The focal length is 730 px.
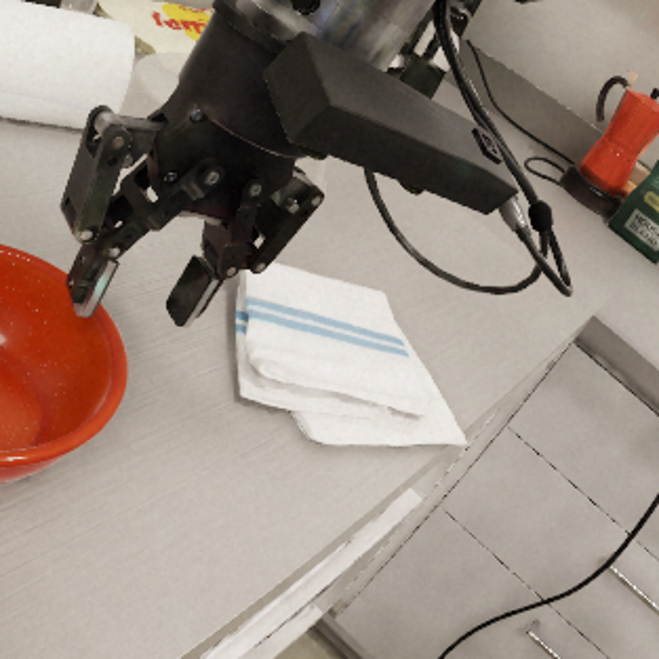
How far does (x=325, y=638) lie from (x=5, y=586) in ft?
4.073

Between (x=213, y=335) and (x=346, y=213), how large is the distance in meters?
0.305

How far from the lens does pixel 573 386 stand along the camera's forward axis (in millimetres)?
949

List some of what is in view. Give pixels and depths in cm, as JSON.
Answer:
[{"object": "white paper towel roll", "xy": [85, 62], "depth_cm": 60.8}]

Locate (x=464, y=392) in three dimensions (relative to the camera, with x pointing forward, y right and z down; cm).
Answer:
(61.4, 11.4, 5.4)

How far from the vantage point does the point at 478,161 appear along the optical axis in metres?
0.292

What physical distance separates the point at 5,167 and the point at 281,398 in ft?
1.018

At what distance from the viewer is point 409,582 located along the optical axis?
119.8 centimetres

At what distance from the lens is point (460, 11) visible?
3.899 ft

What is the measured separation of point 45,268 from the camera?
0.402 metres

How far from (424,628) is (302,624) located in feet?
0.750

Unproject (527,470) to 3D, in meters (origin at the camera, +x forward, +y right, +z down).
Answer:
(1.020, 0.285, 0.204)

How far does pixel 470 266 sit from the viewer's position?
823 mm

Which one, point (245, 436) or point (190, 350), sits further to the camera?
point (190, 350)

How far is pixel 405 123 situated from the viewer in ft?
0.837

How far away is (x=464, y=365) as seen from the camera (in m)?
0.649
